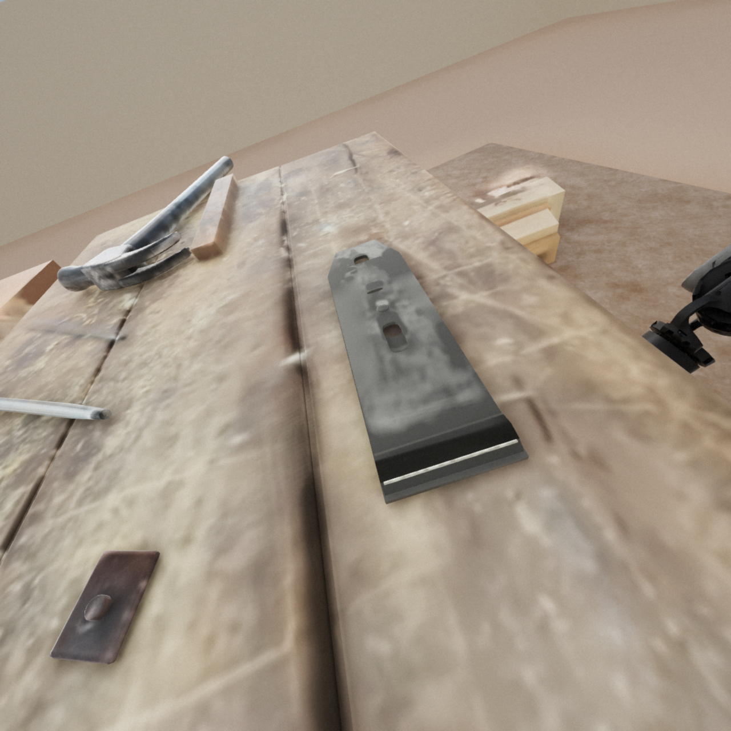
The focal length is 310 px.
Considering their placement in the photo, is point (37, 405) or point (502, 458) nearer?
point (502, 458)

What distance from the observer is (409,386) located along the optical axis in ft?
0.429

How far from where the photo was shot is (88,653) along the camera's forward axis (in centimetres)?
9.6

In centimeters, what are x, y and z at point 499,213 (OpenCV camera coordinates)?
(66.5, -75.2, 154.5)

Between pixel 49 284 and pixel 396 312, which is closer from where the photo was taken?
pixel 396 312

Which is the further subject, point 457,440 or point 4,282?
point 4,282

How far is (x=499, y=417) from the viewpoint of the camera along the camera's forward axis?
0.366ft

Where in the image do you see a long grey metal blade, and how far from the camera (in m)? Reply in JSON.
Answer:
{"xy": [454, 410], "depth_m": 0.119}

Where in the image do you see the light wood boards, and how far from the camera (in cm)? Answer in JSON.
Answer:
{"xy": [543, 190], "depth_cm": 158.7}

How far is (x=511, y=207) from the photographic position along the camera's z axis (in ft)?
5.106

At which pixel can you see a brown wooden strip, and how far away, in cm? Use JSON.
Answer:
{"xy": [216, 231], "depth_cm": 28.9}

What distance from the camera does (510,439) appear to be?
4.15 inches

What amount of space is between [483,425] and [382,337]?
0.065 meters

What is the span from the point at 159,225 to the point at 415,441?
1.190ft

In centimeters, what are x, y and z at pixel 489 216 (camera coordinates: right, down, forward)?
(61.6, -74.1, 155.1)

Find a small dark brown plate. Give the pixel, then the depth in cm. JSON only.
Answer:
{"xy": [119, 600], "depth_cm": 10.4}

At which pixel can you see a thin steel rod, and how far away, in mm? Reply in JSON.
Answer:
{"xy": [8, 405], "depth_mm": 189}

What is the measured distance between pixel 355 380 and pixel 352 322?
1.60 inches

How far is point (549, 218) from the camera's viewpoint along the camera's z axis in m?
1.423

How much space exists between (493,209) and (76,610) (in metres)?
1.869

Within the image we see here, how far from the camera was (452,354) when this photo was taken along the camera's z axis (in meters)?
0.137

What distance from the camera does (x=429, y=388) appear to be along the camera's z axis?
0.419ft
